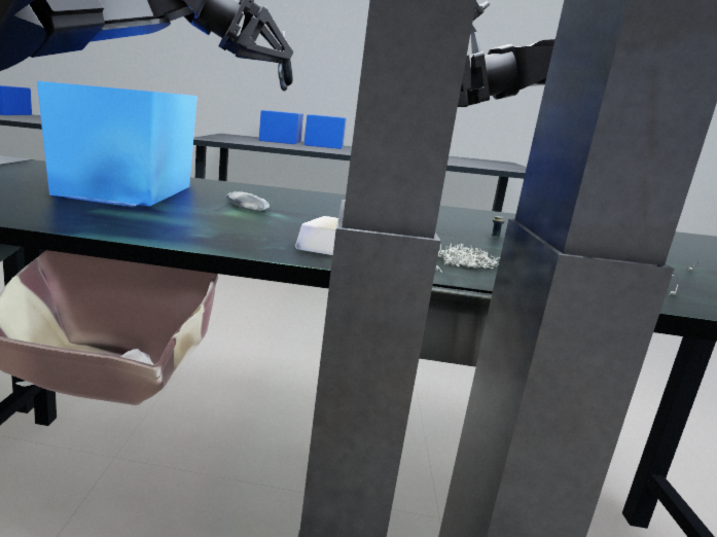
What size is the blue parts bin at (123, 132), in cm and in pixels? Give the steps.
Actual size ≈ 28.0 cm
Edges: (43, 140), (192, 153)
Size in pixels = √((192 - 43)² + (153 - 140)²) = 150 px
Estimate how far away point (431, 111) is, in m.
0.205
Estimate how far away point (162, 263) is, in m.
0.635
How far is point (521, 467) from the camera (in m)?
0.241
